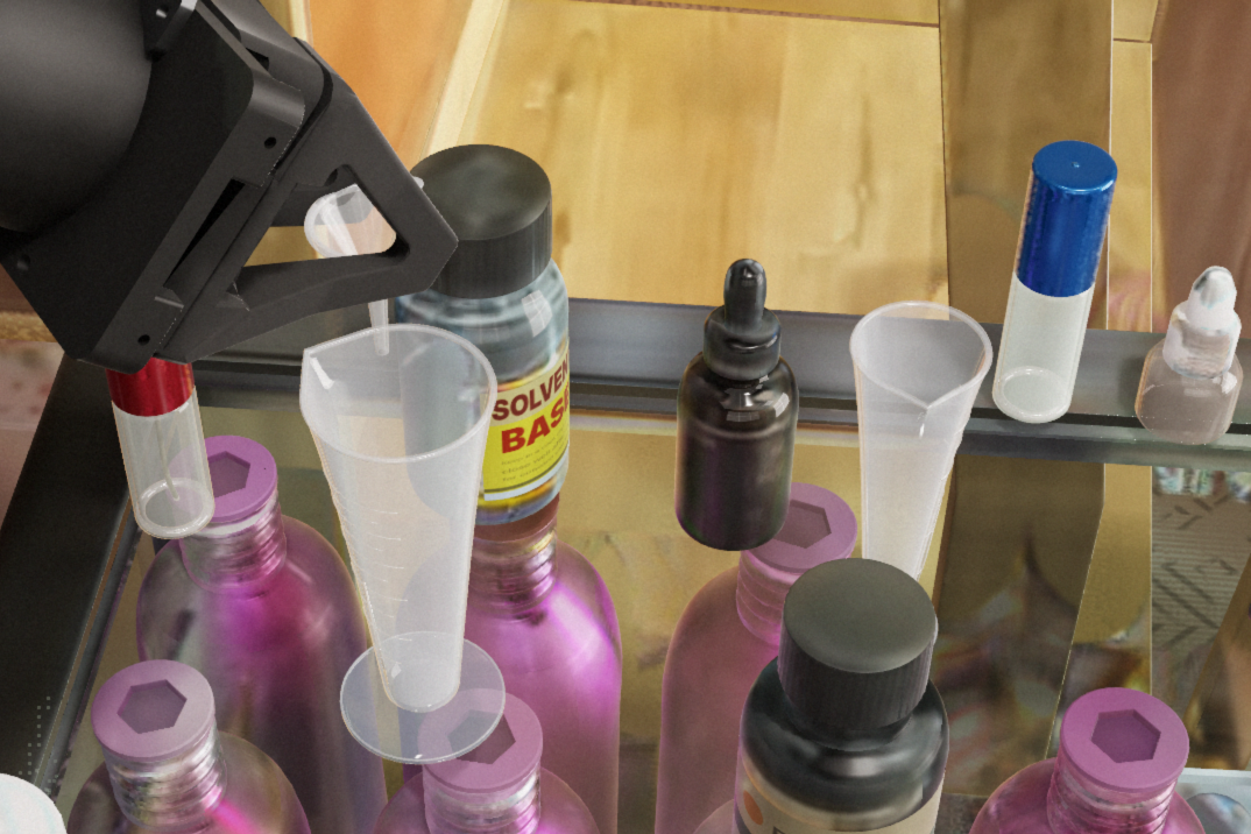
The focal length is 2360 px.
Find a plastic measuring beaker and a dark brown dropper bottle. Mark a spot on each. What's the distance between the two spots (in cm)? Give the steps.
Plastic measuring beaker: at (416, 480), depth ≈ 58.1 cm
Dark brown dropper bottle: at (727, 492), depth ≈ 69.5 cm
Difference across the image ≈ 8.7 cm
Depth difference = 69.5 − 58.1 = 11.4 cm
Distance = √(difference across the image² + depth difference²) = √(8.7² + 11.4²) = 14.3 cm
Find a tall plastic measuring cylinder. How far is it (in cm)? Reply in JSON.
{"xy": [898, 433], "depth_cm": 61.5}
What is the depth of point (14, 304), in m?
2.08
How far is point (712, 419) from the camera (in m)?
0.68
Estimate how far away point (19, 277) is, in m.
0.46
